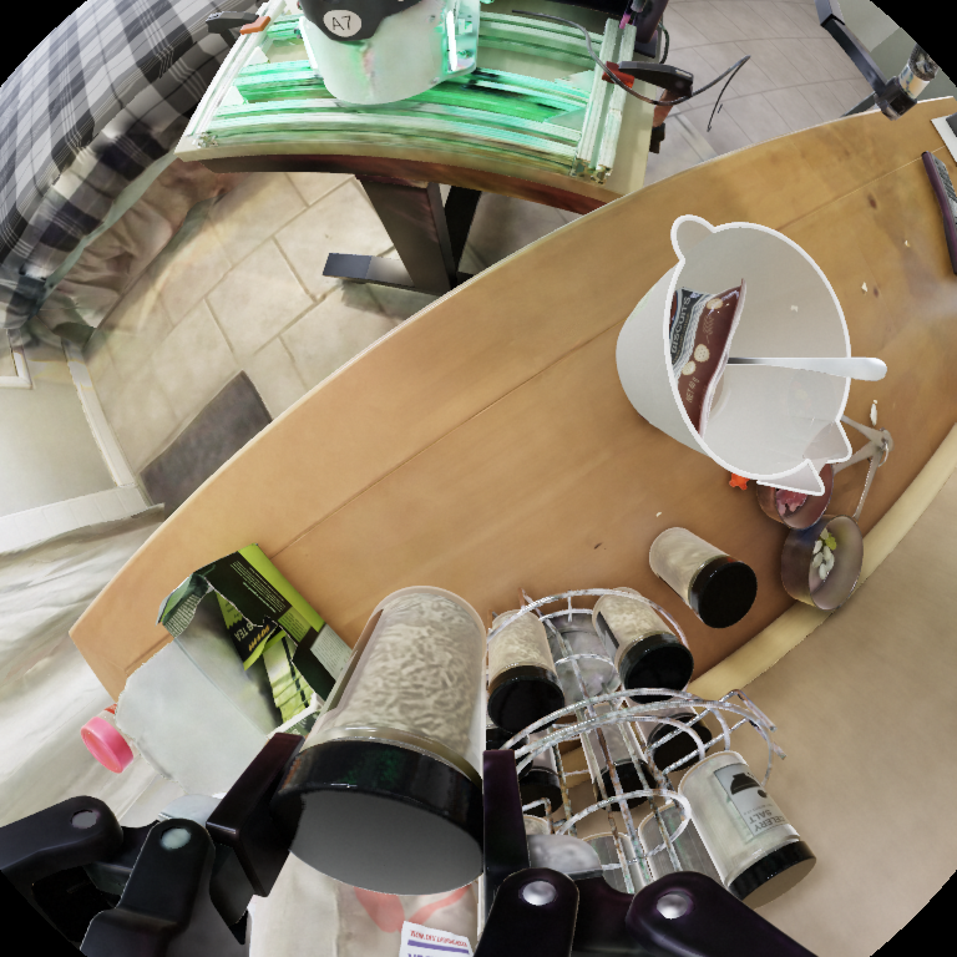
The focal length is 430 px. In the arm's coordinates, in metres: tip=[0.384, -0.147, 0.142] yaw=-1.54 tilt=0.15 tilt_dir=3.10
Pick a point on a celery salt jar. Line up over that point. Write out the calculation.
Celery salt jar: pixel (734, 837)
Where the gripper would land: (424, 649)
Offset right in the picture ≈ 0.140 m
Offset up in the picture ≈ -0.101 m
Picture right, in the arm's axes = (cos(yaw), sin(yaw)) = (cos(-1.54), sin(-1.54)) = (0.031, -1.000)
Picture up, in the arm's axes = (-sin(yaw), cos(yaw)) = (1.000, 0.031)
Move = offset right × picture right + offset up × picture up = 0.140 × (0.031, -1.000) + (-0.101) × (1.000, 0.031) = (-0.097, -0.143) m
Goal = tip + move = (0.384, -0.147) + (-0.097, -0.143) = (0.287, -0.290) m
Length of the move = √((-0.097)² + (-0.143)²) = 0.173 m
Lined up before the move (within 0.02 m)? 0.173 ≥ 0.02, so no
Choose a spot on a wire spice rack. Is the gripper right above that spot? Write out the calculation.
Wire spice rack: pixel (575, 666)
Where the gripper would land: (424, 649)
Offset right in the picture ≈ 0.084 m
Offset up in the picture ≈ -0.085 m
Picture right, in the arm's axes = (cos(yaw), sin(yaw)) = (cos(-1.54), sin(-1.54)) = (0.031, -1.000)
Picture up, in the arm's axes = (-sin(yaw), cos(yaw)) = (1.000, 0.031)
Move = offset right × picture right + offset up × picture up = 0.084 × (0.031, -1.000) + (-0.085) × (1.000, 0.031) = (-0.082, -0.087) m
Goal = tip + move = (0.384, -0.147) + (-0.082, -0.087) = (0.302, -0.234) m
Length of the move = √((-0.082)² + (-0.087)²) = 0.120 m
Lined up (within 0.02 m)? 0.120 ≥ 0.02, so no
